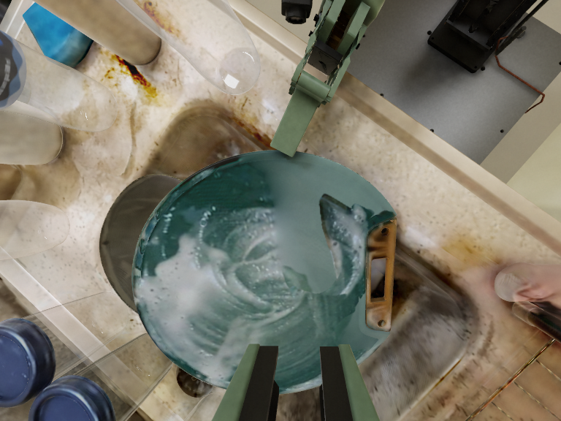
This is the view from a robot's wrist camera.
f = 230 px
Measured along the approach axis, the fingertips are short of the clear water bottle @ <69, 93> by 18.6 cm.
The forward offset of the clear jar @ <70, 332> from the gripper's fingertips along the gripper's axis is 15.5 cm.
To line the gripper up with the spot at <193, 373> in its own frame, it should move 13.4 cm left and 15.6 cm down.
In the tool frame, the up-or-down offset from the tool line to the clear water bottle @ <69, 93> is 17.1 cm up.
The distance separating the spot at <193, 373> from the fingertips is 26.9 cm.
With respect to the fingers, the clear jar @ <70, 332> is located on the left.
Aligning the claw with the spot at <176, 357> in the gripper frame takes 15.0 cm left and 13.0 cm down.
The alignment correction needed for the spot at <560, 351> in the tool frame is 27.7 cm right and 10.6 cm down.
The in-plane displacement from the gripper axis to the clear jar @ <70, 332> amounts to 25.7 cm left and 8.9 cm down.
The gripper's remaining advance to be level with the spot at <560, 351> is 14.8 cm.
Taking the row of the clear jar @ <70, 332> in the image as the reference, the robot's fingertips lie below it.
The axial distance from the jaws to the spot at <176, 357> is 16.8 cm.
